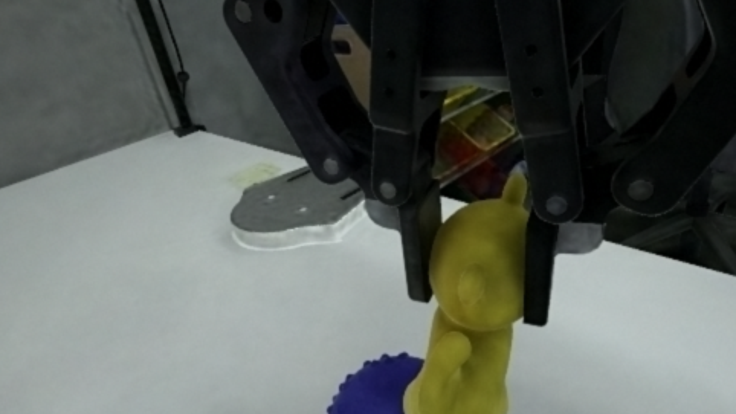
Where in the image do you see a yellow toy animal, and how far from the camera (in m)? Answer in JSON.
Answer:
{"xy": [466, 255], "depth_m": 0.139}

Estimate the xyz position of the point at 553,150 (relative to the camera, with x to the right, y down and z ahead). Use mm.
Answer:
(43, -13, 110)

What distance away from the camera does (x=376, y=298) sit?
429mm

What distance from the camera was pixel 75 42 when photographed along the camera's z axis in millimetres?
925

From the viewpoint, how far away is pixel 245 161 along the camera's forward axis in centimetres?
81.9

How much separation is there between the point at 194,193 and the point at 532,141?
2.245ft

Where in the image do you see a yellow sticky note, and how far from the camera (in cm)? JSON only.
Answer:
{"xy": [258, 170], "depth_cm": 76.2}

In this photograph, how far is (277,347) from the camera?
15.43 inches

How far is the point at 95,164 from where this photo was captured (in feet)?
3.080

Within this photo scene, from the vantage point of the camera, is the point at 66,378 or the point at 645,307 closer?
the point at 645,307

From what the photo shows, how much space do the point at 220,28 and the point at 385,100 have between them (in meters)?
1.250

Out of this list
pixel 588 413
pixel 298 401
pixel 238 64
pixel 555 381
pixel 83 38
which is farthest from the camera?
pixel 238 64

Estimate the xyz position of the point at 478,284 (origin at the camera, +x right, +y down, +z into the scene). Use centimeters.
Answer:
(3.1, 2.2, 13.0)

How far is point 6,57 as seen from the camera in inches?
33.89

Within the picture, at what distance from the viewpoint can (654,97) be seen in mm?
1158

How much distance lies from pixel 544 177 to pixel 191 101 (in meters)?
1.107

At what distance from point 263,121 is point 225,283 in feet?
3.134

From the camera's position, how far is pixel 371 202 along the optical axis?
0.148m

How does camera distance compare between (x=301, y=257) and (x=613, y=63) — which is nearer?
(x=301, y=257)
